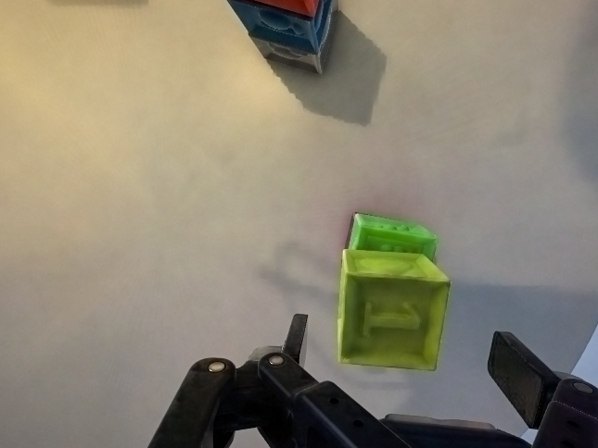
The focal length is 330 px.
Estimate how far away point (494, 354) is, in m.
0.15
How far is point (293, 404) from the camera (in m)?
0.09
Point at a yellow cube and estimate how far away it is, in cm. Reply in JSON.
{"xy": [389, 292], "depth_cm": 17.2}
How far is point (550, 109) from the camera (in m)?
0.29
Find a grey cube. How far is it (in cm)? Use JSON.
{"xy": [316, 62], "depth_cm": 25.9}
